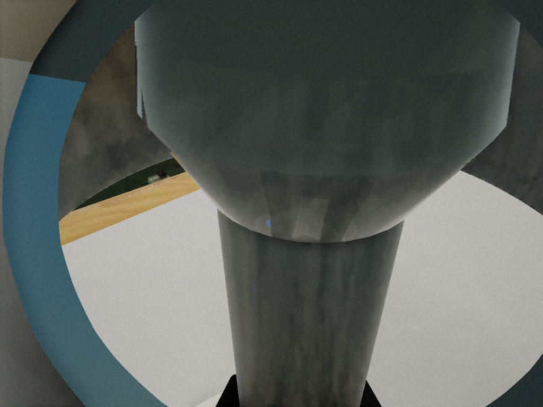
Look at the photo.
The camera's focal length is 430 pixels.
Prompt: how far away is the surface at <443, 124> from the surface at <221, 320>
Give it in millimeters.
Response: 222

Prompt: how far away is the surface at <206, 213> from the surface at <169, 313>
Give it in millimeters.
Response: 102

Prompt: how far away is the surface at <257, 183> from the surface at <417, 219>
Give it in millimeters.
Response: 309

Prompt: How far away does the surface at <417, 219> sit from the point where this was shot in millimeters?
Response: 324

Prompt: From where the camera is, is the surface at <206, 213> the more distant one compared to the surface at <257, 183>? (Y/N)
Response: Y

